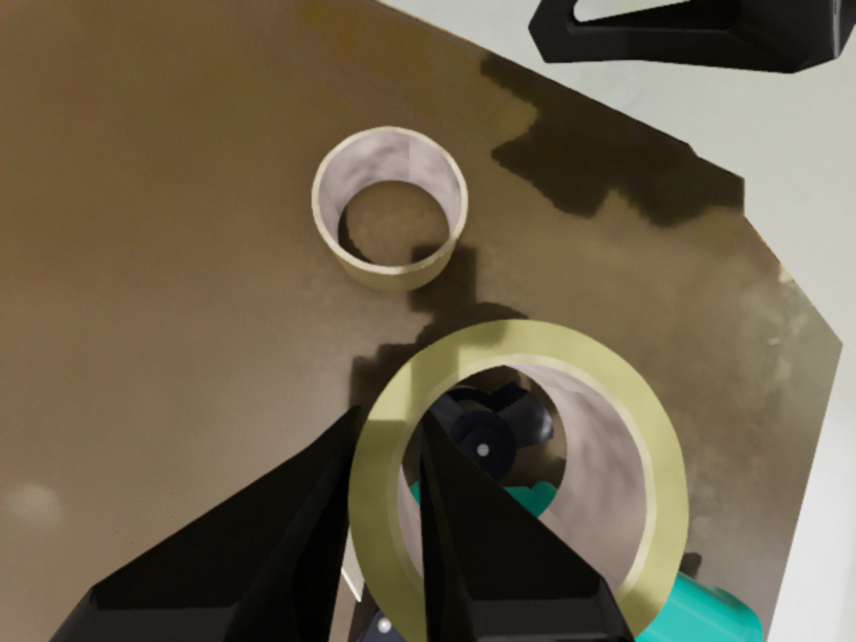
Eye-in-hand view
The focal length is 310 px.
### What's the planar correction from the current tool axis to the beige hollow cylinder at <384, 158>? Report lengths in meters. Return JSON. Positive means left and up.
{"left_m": 0.008, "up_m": 0.092}

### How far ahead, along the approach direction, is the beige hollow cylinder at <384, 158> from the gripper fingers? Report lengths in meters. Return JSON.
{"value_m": 0.132}

